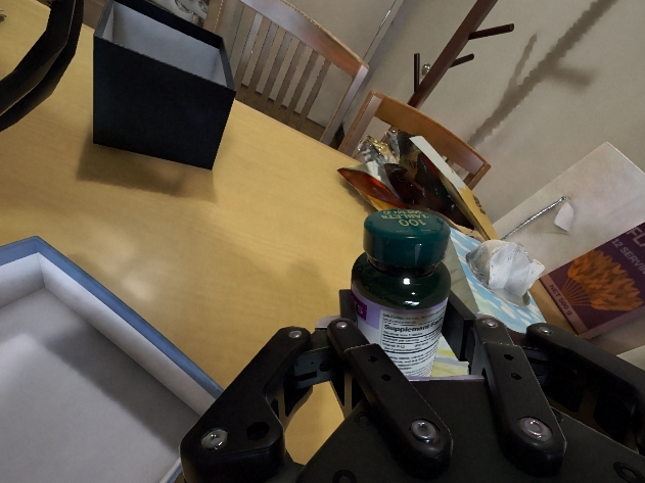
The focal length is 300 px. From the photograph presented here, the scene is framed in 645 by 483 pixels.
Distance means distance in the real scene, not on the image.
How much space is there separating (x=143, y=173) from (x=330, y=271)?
239 millimetres

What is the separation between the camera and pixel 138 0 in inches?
14.54

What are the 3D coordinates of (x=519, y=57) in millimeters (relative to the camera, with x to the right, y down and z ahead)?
(762, -703, 1114)

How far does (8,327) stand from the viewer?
19.9 cm

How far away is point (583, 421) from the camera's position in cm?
9.3

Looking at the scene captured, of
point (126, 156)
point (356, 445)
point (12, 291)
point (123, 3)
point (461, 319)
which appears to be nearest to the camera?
point (356, 445)

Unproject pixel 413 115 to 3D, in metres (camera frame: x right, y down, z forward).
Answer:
(0.257, -0.348, 0.821)

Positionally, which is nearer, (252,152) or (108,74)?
(108,74)

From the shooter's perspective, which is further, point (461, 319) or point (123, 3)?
point (123, 3)

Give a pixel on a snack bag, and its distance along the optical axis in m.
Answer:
(444, 194), 0.505 m

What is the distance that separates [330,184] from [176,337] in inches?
14.28

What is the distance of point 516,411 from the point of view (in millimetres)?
67

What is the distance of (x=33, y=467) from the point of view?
0.539ft

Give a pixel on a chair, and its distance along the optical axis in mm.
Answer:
[344,60], 937 mm

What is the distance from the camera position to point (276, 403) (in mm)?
94

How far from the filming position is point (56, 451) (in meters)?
0.172

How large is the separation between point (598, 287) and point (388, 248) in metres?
0.778

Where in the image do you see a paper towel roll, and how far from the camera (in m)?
(627, 202), 0.431 m

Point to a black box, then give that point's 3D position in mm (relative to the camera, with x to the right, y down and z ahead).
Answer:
[184, 94], at (-140, -151, 320)

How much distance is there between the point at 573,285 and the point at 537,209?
0.971 ft

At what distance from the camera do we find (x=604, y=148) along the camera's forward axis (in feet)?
1.515
